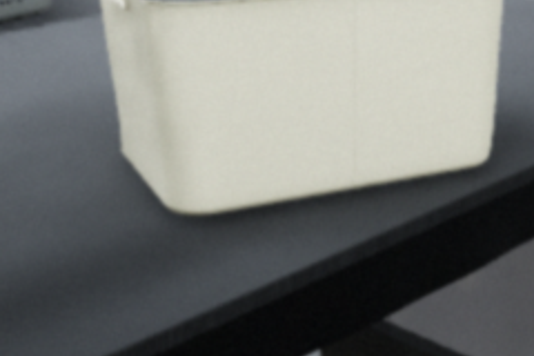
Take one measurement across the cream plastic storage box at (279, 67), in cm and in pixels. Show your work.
Real size ≈ 35.1 cm
Opposite edges: (113, 81), (498, 49)
Size in pixels = √((498 − 113)² + (81 − 49)²) = 386 px
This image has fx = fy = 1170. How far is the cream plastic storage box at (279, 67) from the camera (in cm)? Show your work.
Distance = focal length × real size / size in pixels = 1170 × 35.1 / 386 = 106.4 cm
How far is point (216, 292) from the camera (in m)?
0.86
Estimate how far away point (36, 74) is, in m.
1.43
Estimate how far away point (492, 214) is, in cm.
108.0
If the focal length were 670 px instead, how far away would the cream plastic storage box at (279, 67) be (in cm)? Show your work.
Distance = focal length × real size / size in pixels = 670 × 35.1 / 386 = 60.9 cm
